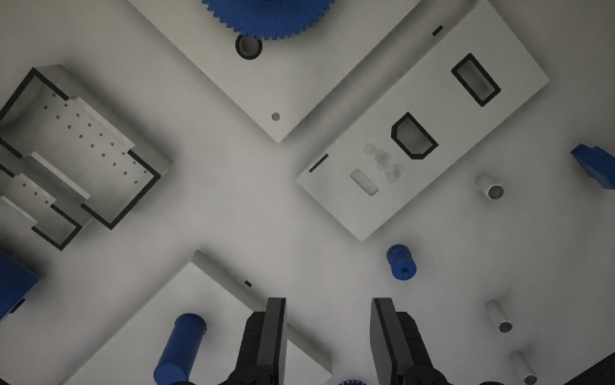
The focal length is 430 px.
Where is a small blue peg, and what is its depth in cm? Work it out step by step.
Pixel: (403, 259)
Edges: (395, 245), (407, 280)
Apparent size = sqrt((407 - 395)^2 + (280 - 245)^2) = 37 px
Physical size ≈ 1.9 cm
Distance = focal length * physical size / apparent size = 430 * 1.9 / 37 = 22.1 cm
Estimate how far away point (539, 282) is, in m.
0.24
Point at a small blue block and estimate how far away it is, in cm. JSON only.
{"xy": [586, 155], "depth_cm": 19.8}
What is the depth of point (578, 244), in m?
0.23
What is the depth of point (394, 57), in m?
0.20
